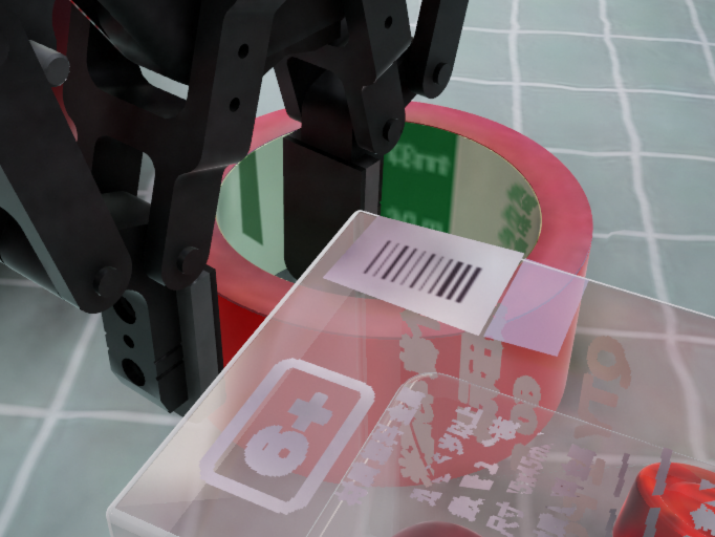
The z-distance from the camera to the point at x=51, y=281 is 18cm.
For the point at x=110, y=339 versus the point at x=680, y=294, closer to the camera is the point at x=110, y=339.
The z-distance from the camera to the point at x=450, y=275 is 18cm.
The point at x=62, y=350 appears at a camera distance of 28cm.
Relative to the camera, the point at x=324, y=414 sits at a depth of 15cm.
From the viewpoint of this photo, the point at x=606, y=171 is 36cm away.
